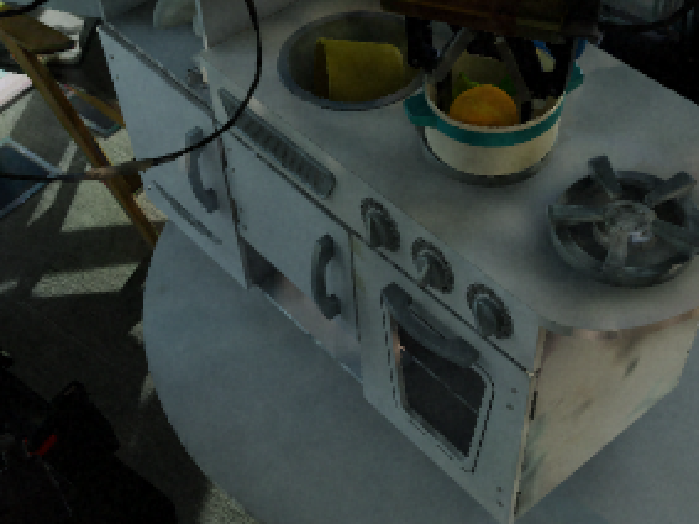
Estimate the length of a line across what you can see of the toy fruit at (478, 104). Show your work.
Actual size ≈ 5.3 cm
Edge pixels: (454, 101), (516, 109)
Size in the image = √((516 - 454)² + (109 - 101)²) = 63 px
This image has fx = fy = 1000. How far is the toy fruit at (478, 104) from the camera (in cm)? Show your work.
Distance = focal length × actual size / size in the image = 1000 × 5.3 / 63 = 84.1 cm
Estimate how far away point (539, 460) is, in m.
1.080
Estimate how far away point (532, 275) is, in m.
0.861
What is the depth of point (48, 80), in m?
2.281
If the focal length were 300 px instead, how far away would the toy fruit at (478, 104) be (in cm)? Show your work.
Distance = focal length × actual size / size in the image = 300 × 5.3 / 63 = 25.2 cm
